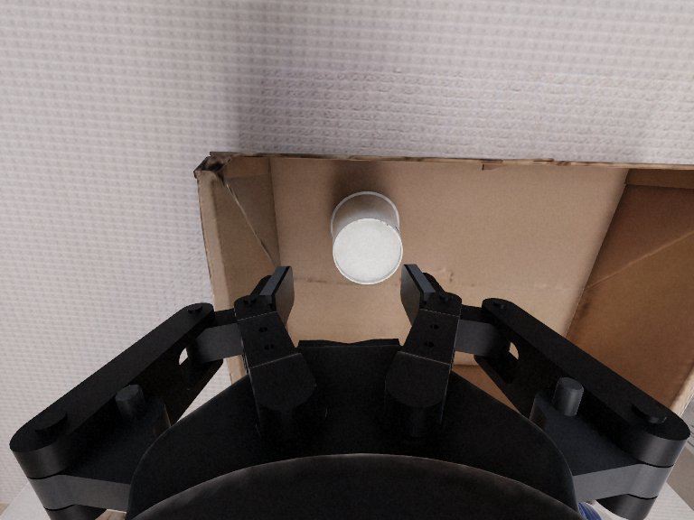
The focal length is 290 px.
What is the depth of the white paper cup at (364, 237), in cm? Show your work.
Real size ~ 5.0 cm
Endpoints: (332, 241), (400, 234)
Apparent size = sqrt((400 - 332)**2 + (241 - 234)**2) = 68 px
Distance from the camera = focal length * real size / apparent size = 290 * 5.0 / 68 = 21.3 cm
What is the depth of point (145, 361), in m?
0.078
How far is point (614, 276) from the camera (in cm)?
27.8
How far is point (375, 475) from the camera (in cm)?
2.5
